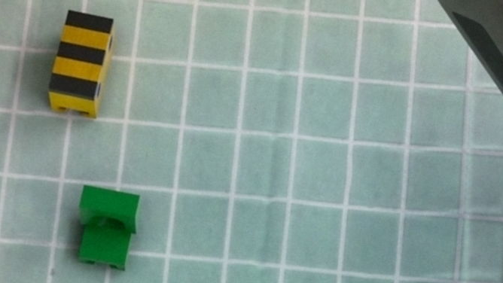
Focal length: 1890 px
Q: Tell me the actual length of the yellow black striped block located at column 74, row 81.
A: 0.07 m.
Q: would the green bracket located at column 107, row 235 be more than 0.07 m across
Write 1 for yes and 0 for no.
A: 0
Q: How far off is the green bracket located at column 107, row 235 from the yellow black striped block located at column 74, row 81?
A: 0.11 m.
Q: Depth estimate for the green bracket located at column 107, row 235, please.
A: 1.28 m.
